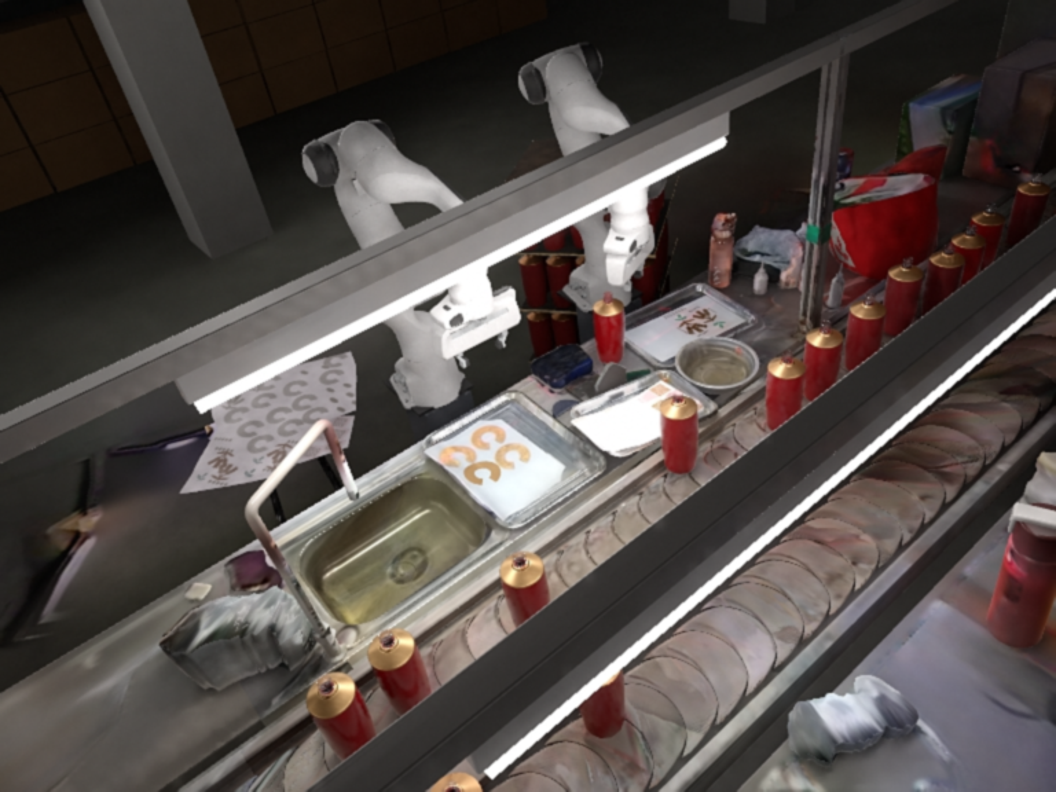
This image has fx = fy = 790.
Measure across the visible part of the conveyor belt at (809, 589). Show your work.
Physical span ≈ 17.1 cm
Edge pixels: (773, 548), (831, 615)
Span in the image = √((831 - 773)² + (615 - 548)²) = 89 px
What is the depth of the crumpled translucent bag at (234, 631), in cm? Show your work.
Physical span ≈ 16.1 cm
Edge pixels: (225, 596), (247, 676)
Span in the image = √((247 - 225)² + (676 - 596)²) = 83 px
Depth = focal length · physical span / span in the image = 790 · 16.1 / 83 = 153.2 cm
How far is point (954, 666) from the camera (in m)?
1.338
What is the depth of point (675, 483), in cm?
172.6
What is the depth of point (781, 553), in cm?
154.3
